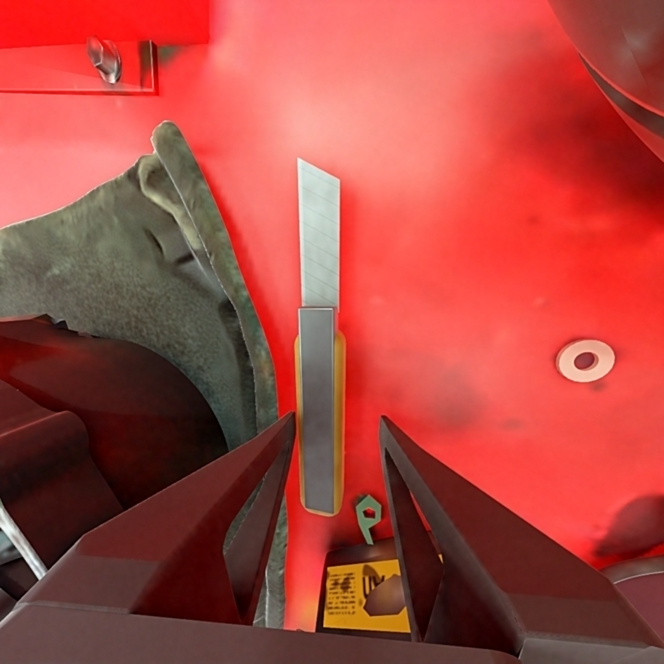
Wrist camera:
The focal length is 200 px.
**What's the distance between the surface at (8, 297) and the small washer near (569, 353)?**
Roughly 34.0 cm.

**Along the optical axis, what's the offset from the surface at (248, 484) to the surface at (8, 297)?**
Roughly 8.6 cm.

**More than 30 cm between the camera and the green gasket scrap near (361, 506)?**
Nope.

**Guess how far the surface at (118, 495) is from the lens.**
Roughly 6.9 cm.

**Hey, which is nearer the camera, the surface at (173, 246) or the small washer near (569, 353)?**
The small washer near (569, 353).

